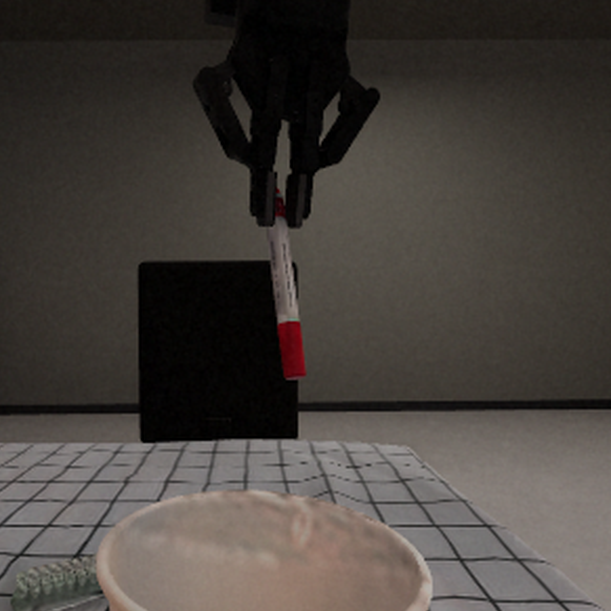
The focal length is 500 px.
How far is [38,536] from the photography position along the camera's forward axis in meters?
0.340

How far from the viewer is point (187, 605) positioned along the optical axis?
13.6cm

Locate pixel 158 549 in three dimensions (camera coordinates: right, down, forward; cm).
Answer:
(-4.2, 6.8, 13.0)

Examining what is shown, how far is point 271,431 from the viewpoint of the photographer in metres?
1.216

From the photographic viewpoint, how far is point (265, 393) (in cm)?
121.5

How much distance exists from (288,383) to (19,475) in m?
0.798

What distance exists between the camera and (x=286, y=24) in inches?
12.63

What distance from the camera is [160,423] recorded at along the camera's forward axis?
1.176 m

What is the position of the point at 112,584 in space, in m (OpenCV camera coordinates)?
(-0.038, 0.055, 0.090)

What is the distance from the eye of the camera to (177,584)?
134 mm

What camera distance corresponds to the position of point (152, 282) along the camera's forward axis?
1178 mm

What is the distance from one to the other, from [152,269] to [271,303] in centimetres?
30.5

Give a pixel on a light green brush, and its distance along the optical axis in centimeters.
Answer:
(36,597), 25.3 centimeters
